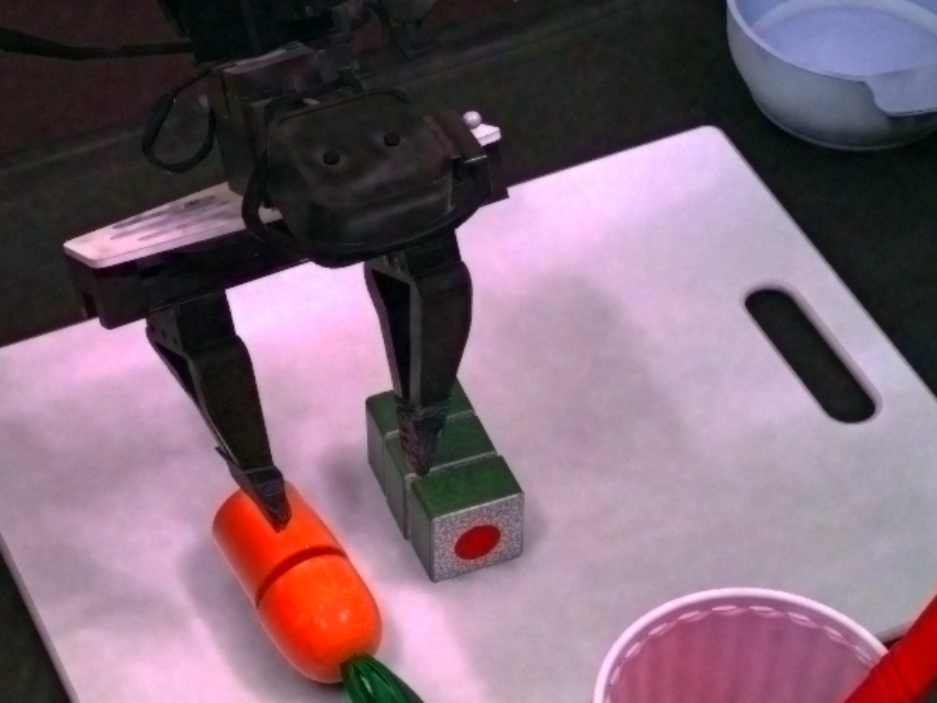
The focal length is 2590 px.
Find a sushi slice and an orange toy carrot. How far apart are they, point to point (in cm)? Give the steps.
Sushi slice: at (445, 508), depth ≈ 94.3 cm
Orange toy carrot: at (325, 649), depth ≈ 91.4 cm
Difference across the image ≈ 6.7 cm
Depth difference = 94.3 - 91.4 = 2.9 cm
Distance = √(difference across the image² + depth difference²) = √(6.7² + 2.9²) = 7.3 cm
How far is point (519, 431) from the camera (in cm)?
101.7
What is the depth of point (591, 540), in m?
0.979
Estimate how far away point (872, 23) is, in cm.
117.1
